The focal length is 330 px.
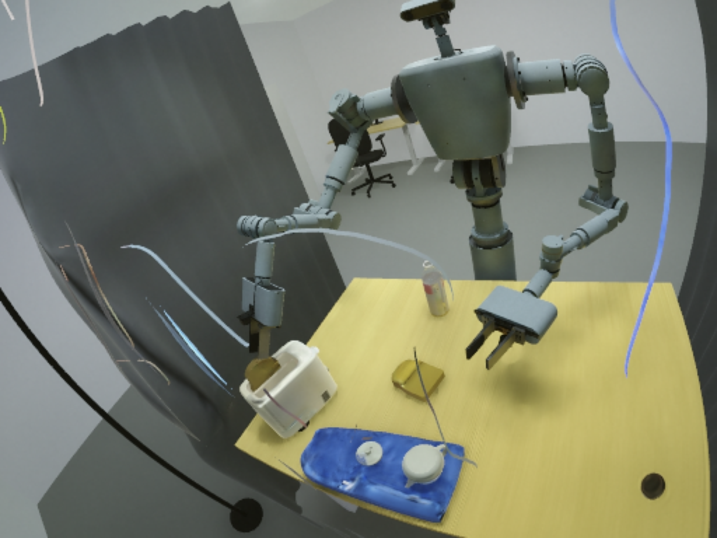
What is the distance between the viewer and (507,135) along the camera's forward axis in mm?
820

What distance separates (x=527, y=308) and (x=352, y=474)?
51.8cm

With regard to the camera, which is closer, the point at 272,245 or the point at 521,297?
the point at 521,297

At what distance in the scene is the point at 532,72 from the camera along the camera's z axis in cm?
66.6

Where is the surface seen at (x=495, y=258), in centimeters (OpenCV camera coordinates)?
(46.6, -3.6, 107.8)

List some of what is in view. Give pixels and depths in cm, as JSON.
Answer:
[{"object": "bottle", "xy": [439, 299], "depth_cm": 99.1}, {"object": "white teapot lid", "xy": [374, 450], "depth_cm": 67.2}, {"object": "brown toast slice", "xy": [256, 374], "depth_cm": 79.7}]

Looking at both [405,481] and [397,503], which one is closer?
[397,503]

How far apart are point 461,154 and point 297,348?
0.712 meters

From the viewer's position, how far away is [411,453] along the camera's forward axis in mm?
593

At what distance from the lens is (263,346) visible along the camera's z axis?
78.1cm

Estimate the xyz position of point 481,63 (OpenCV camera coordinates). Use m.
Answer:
(0.304, -0.509, 0.684)

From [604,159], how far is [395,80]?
626mm

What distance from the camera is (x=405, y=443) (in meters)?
0.689

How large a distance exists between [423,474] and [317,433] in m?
0.310

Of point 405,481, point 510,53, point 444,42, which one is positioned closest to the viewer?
point 405,481

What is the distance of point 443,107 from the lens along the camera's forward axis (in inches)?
32.18

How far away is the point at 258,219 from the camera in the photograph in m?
0.756

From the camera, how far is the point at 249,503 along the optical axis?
4.437 ft
